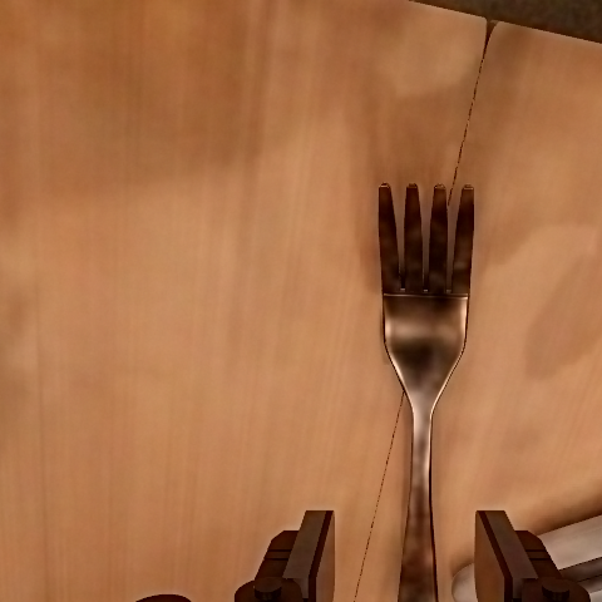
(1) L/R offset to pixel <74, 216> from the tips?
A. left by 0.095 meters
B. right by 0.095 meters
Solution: A. left by 0.095 meters
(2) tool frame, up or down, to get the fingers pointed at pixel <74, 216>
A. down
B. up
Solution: B. up
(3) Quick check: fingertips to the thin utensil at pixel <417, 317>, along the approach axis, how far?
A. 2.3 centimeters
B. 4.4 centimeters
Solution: B. 4.4 centimeters
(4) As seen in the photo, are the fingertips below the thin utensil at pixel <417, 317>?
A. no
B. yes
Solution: B. yes
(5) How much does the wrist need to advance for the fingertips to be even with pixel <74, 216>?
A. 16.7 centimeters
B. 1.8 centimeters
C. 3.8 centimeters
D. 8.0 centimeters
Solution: C. 3.8 centimeters
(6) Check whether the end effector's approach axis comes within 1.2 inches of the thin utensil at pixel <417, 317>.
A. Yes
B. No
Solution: B. No
